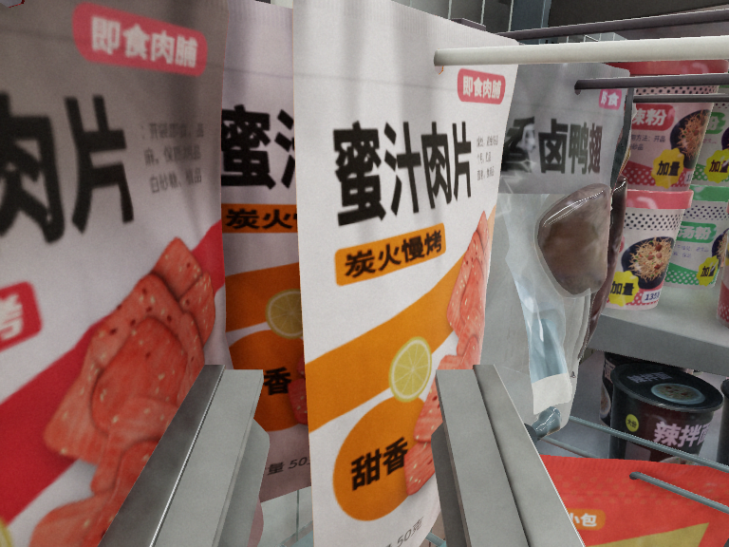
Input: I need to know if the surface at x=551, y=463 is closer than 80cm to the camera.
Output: Yes
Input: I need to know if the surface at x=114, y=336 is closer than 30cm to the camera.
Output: Yes
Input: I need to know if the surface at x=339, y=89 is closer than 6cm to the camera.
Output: No
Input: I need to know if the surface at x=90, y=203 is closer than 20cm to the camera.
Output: Yes
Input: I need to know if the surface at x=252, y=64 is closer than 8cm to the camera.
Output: No
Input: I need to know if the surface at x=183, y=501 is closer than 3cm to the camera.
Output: No
